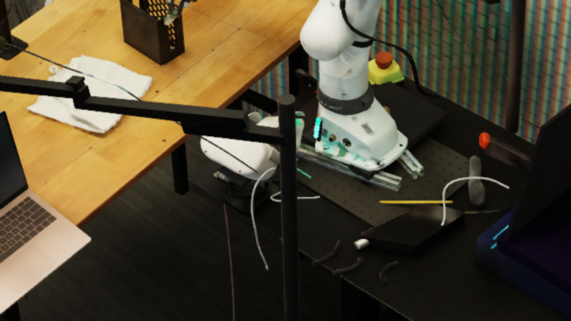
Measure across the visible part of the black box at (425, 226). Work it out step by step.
True size ≈ 21.0 cm
Endpoints: (377, 248), (462, 211)
Size in pixels = √((462 − 377)² + (248 − 211)²) = 93 px
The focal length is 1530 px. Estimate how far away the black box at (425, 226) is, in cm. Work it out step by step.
Depth = focal length × true size ÷ size in pixels = 1530 × 21.0 ÷ 93 = 345.5 cm
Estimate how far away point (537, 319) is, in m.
3.192
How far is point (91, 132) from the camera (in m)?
3.500
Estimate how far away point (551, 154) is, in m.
3.153
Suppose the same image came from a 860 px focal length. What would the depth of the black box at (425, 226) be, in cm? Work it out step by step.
Depth = focal length × true size ÷ size in pixels = 860 × 21.0 ÷ 93 = 194.2 cm
